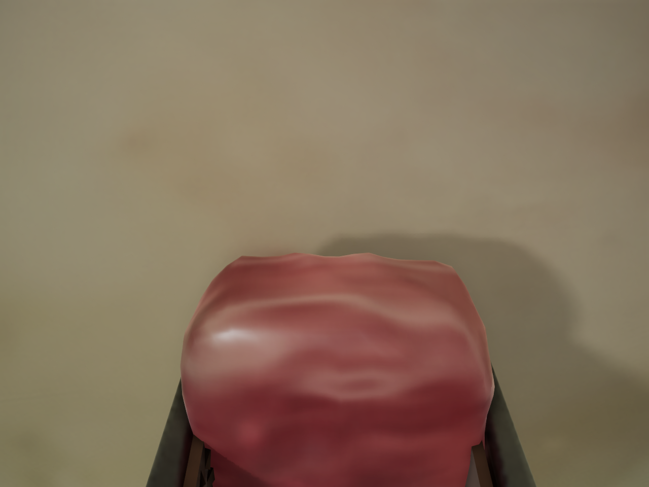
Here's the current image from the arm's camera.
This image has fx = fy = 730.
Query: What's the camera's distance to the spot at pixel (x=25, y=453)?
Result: roughly 19.1 centimetres
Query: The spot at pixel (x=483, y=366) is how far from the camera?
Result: roughly 11.5 centimetres
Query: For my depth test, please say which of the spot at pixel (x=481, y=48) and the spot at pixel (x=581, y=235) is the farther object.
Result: the spot at pixel (x=581, y=235)
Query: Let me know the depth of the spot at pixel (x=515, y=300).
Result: roughly 16.7 centimetres
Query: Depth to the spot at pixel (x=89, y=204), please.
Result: roughly 15.2 centimetres
